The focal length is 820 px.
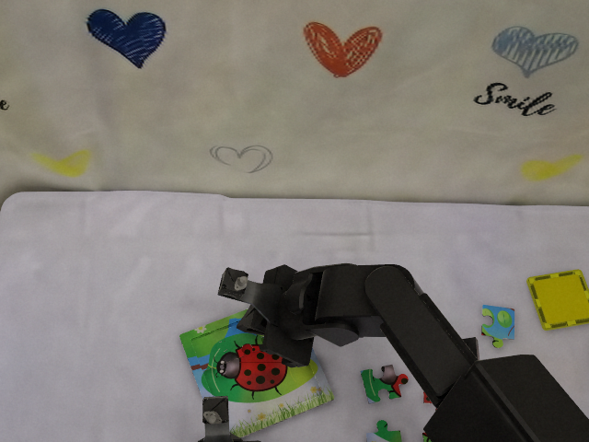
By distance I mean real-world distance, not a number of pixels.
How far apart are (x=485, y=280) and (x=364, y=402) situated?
0.232 metres

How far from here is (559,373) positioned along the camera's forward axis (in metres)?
1.019

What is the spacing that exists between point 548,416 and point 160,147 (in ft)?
1.868

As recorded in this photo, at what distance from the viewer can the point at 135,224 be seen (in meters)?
1.099

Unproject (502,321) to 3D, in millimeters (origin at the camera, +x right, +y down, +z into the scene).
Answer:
(263, 128, 1045)

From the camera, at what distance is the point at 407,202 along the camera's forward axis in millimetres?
1128

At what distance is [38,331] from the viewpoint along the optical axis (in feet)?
3.362

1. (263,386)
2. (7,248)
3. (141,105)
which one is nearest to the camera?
(141,105)

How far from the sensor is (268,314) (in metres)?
0.898

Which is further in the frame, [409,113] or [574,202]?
[574,202]

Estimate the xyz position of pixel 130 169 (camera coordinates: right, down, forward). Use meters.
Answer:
(-0.215, -0.067, 1.074)

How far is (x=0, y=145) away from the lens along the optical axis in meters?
1.004

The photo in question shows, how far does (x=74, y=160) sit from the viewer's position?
3.357ft

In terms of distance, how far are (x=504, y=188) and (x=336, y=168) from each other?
22.9 centimetres

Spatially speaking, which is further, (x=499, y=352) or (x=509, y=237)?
(x=509, y=237)

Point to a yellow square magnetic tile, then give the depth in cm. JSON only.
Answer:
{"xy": [550, 294], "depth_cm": 106.3}

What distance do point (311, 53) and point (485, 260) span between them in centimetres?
41.0

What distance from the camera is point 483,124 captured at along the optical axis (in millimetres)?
954
